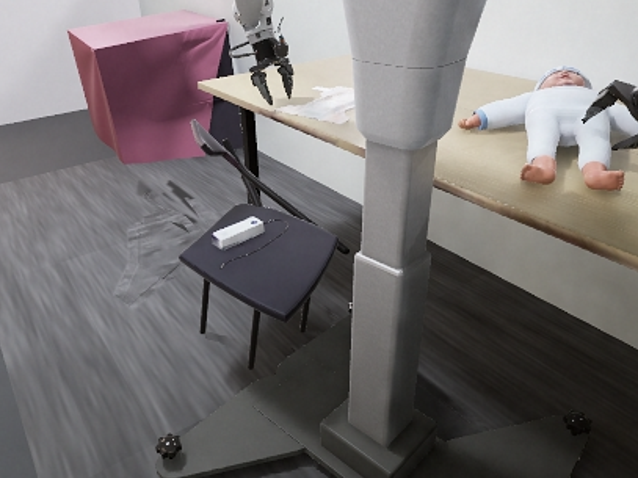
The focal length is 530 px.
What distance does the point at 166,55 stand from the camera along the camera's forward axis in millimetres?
3057

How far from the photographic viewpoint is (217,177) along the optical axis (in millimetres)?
2993

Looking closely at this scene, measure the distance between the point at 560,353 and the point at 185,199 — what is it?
1874 mm

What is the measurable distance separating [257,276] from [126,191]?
5.812ft

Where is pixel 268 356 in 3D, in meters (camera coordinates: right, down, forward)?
(-0.167, 0.384, 1.715)

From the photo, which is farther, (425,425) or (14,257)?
(14,257)

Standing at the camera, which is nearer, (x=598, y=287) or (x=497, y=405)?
(x=497, y=405)

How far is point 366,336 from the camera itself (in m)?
1.152

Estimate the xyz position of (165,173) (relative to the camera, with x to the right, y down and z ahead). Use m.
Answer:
(-0.918, -0.392, 3.065)

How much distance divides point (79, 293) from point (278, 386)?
38.56 inches

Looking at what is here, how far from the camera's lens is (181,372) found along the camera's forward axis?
1.650 m

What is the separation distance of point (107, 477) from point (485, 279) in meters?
1.487

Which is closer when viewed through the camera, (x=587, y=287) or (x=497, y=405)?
(x=497, y=405)

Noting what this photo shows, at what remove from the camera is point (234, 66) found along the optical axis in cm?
328.1

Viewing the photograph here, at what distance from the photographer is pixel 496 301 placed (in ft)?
6.475

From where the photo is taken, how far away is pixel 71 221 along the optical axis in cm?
254.1

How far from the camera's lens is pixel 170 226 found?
249.0 cm
